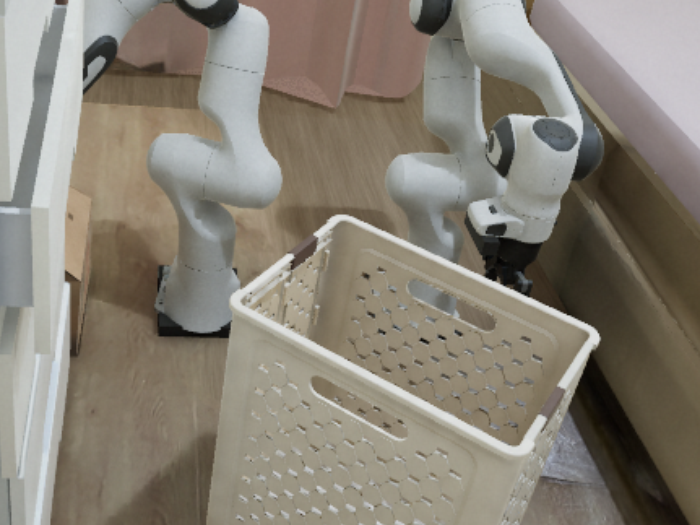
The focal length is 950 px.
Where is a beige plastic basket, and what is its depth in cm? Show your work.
Position in the image: (387, 509)
Edge pixels: (224, 382), (522, 518)
Apparent size = √((522 − 224)² + (518 − 382)²) = 328 px
True size ≈ 43.6 cm
Distance from the camera = focal length × true size ÷ apparent size = 950 × 43.6 ÷ 328 = 126.3 cm
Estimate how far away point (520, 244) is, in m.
1.478
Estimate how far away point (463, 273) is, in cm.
131.8
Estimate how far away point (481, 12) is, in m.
1.614
